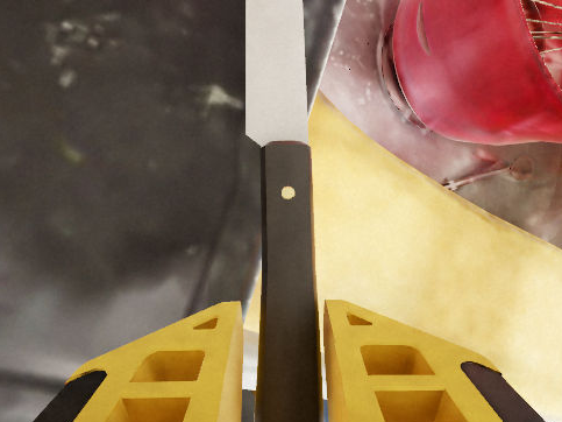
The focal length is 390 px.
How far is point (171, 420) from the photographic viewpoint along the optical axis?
63mm

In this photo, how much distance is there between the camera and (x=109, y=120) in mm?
125

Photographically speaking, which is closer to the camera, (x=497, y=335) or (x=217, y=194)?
(x=217, y=194)

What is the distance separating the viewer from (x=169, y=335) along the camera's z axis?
7.6cm

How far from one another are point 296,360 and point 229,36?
0.114 meters

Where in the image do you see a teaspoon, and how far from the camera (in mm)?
(517, 170), 411 mm

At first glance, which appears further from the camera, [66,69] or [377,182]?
[377,182]

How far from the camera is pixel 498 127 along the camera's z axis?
0.957 feet

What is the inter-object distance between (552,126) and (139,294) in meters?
0.263

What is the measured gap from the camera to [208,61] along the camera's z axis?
0.139 meters

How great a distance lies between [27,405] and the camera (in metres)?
0.115

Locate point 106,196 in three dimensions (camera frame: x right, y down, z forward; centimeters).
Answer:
(-5.6, -0.5, 12.4)

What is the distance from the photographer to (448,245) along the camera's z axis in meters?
0.198

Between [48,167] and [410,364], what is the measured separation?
11.3cm

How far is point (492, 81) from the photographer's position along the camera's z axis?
0.820 ft

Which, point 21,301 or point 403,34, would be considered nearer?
point 21,301

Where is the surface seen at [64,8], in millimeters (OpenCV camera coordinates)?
(-69, -64, 121)

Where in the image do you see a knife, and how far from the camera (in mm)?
[283,160], 93 mm
